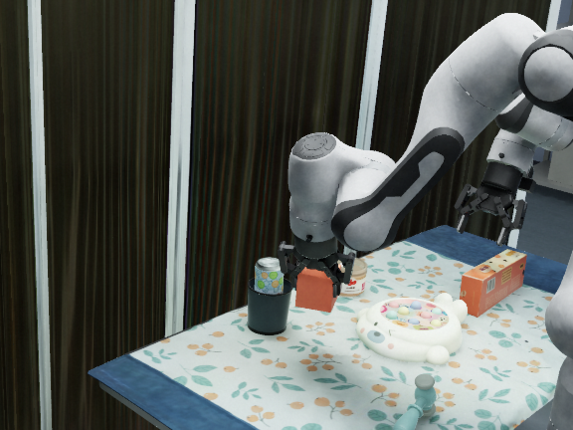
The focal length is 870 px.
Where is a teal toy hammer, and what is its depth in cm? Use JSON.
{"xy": [426, 398], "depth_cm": 146.8}
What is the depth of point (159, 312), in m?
2.309
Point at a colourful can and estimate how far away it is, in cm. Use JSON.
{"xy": [273, 279], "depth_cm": 169.0}
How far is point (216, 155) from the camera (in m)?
2.261
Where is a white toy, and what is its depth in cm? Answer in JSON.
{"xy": [420, 325], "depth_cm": 170.8}
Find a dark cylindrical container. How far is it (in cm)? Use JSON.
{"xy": [271, 319], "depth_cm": 171.0}
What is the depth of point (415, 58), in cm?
234.1
